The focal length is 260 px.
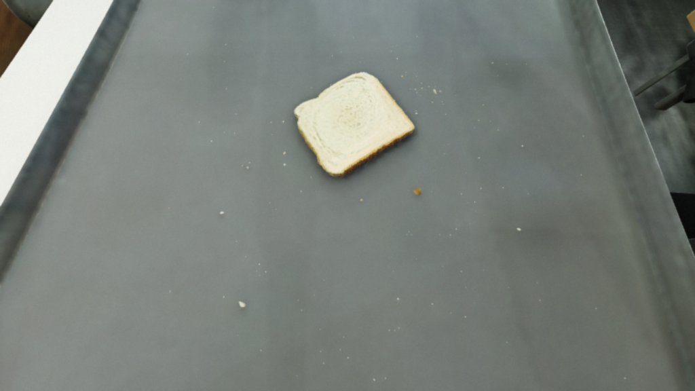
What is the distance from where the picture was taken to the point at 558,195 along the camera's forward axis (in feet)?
0.82

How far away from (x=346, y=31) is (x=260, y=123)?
0.17 metres

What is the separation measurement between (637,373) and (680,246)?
0.11 metres

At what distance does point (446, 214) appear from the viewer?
0.25 m

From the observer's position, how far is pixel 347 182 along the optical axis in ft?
0.86

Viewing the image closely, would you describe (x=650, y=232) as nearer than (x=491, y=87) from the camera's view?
Yes

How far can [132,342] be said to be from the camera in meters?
0.22

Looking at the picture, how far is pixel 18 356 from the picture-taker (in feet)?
0.72

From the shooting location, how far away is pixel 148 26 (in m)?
0.35

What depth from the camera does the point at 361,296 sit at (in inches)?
8.84

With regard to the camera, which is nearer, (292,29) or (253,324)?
(253,324)

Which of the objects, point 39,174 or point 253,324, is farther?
point 39,174

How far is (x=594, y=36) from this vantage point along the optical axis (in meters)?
0.30

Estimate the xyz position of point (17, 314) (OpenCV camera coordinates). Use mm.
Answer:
(-296, 107, 230)

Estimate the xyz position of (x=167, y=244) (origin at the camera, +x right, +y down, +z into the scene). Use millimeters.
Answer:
(-173, 47, 247)

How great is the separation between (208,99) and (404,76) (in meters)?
0.23

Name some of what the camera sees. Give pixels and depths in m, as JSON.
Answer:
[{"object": "bread slice", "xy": [337, 116], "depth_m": 0.278}]

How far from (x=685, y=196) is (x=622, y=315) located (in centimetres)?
96.4
